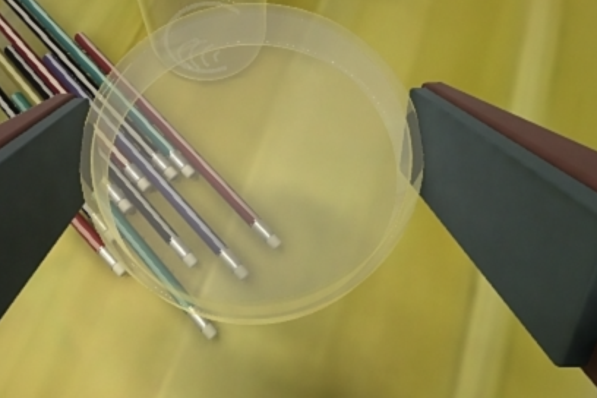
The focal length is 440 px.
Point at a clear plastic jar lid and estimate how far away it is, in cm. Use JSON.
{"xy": [316, 135], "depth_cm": 9.1}
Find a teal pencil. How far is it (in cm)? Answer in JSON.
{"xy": [75, 54], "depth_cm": 27.1}
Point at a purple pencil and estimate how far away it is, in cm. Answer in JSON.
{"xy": [62, 76], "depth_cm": 26.5}
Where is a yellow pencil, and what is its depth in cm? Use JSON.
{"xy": [25, 89], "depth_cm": 26.1}
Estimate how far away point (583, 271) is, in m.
0.046
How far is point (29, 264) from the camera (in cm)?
7.0
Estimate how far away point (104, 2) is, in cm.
29.4
